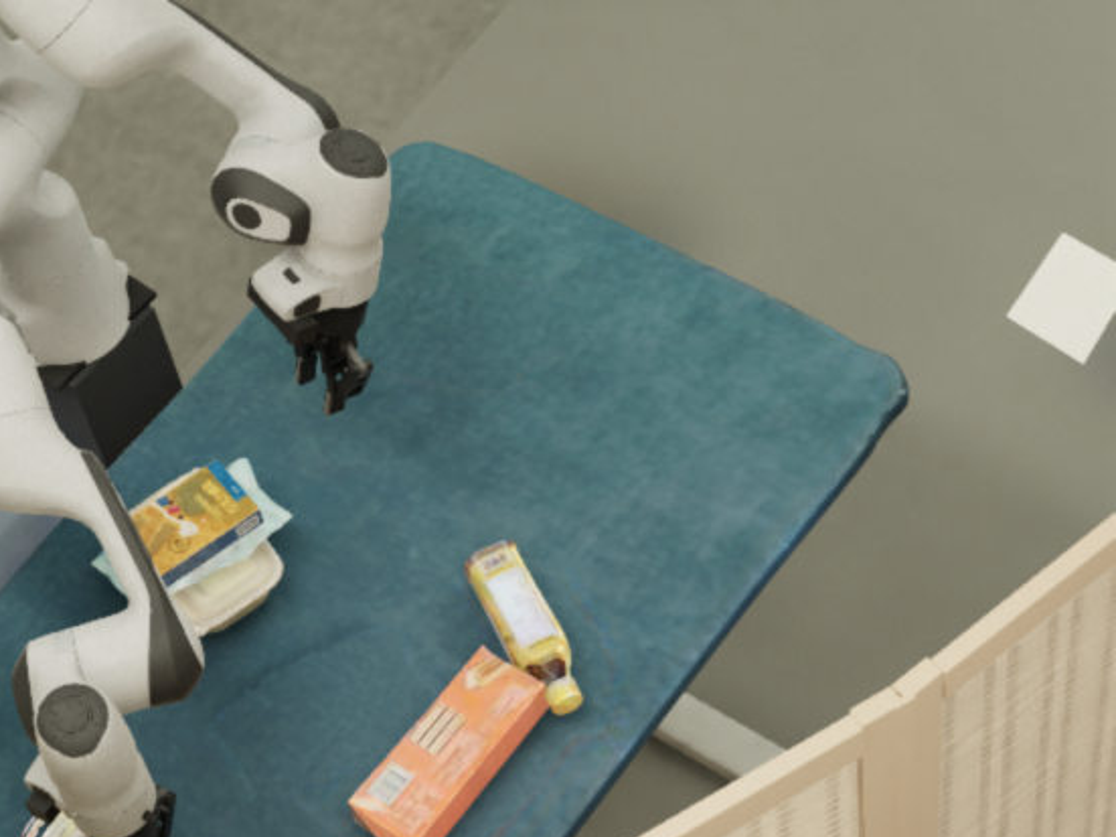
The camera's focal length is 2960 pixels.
How far is the orange red box located at x=462, y=734 from where the picture was taken (feet)? A rough figure will do. Answer: approximately 10 ft
